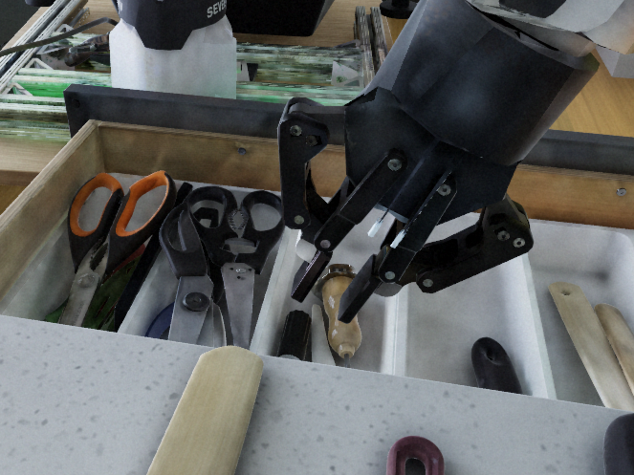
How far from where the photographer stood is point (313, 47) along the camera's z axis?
3.059 ft

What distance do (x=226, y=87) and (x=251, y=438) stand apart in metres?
0.597

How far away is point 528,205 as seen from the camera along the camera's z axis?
0.594m

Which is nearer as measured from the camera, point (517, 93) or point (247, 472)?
point (247, 472)

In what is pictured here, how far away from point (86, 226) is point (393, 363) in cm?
30.5

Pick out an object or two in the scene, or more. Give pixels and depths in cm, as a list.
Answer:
- black handled scissors (240,296): 47.6 cm

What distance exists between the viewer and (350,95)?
2.677 ft

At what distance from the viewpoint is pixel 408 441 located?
0.234 metres

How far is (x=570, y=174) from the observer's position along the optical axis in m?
0.573

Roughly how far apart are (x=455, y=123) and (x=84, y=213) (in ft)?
1.306

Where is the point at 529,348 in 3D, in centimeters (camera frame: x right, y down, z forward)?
(14.7, 7.8, 47.6)

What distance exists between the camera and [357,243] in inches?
24.31

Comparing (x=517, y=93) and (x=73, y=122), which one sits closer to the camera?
(x=517, y=93)

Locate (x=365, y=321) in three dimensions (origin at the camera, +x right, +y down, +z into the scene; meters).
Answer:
(0.039, 0.068, 0.535)

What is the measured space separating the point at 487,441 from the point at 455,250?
12.8 cm

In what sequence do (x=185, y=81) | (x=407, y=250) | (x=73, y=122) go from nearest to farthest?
(x=407, y=250), (x=73, y=122), (x=185, y=81)

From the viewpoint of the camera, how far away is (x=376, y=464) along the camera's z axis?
0.235m

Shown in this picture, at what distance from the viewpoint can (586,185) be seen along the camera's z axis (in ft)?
1.887
